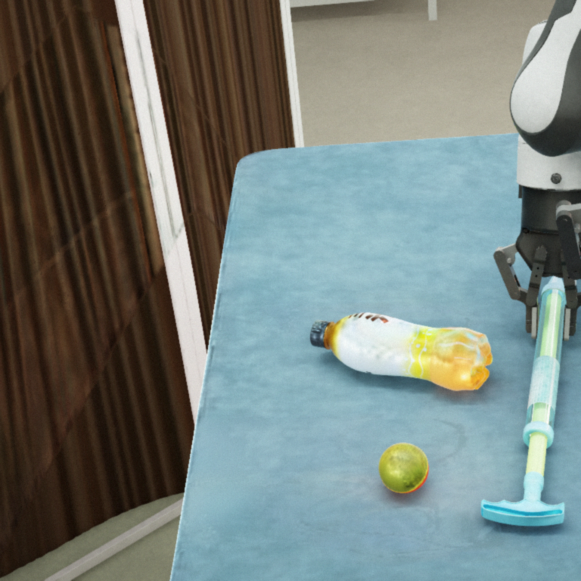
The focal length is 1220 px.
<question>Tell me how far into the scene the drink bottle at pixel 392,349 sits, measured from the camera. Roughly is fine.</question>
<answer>1.3 m.</answer>
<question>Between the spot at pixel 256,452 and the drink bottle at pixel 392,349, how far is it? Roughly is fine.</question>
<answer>0.2 m.</answer>
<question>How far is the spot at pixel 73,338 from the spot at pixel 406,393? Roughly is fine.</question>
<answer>0.9 m.</answer>
